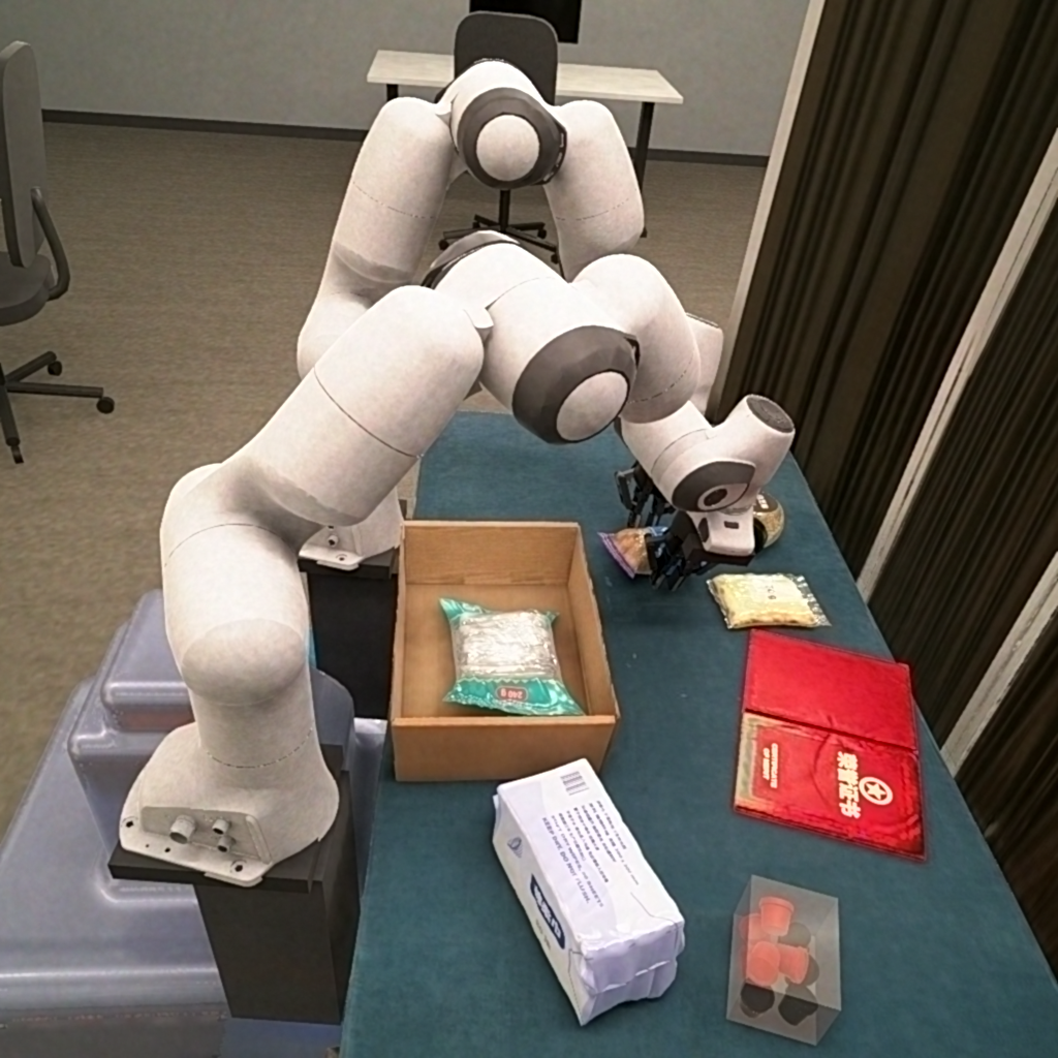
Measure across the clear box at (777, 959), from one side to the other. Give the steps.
Real size: about 10.8 cm
Opposite edges: (730, 956), (839, 964)
Size in the image = sqrt((839 - 730)^2 + (964 - 956)^2) = 109 px
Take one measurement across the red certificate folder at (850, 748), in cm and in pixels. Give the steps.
Real size: about 22.0 cm
Opposite edges: (741, 722), (918, 764)
Size in the image = sqrt((918 - 741)^2 + (764 - 722)^2) = 182 px
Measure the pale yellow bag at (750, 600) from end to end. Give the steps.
Real size: about 15.5 cm
Opposite edges: (716, 601), (815, 599)
Size in the image = sqrt((815 - 716)^2 + (601 - 599)^2) = 99 px
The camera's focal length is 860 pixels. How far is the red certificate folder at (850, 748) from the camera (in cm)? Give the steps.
Distance = focal length * real size / size in the image = 860 * 22.0 / 182 = 104.0 cm
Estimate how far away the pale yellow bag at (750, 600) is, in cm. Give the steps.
Distance = focal length * real size / size in the image = 860 * 15.5 / 99 = 134.6 cm
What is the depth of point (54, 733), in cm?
146.3
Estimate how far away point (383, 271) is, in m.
1.043
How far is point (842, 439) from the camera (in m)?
1.878
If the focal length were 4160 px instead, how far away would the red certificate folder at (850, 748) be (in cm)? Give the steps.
Distance = focal length * real size / size in the image = 4160 * 22.0 / 182 = 502.9 cm
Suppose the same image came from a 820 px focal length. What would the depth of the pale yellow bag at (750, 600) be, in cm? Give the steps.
Distance = focal length * real size / size in the image = 820 * 15.5 / 99 = 128.4 cm
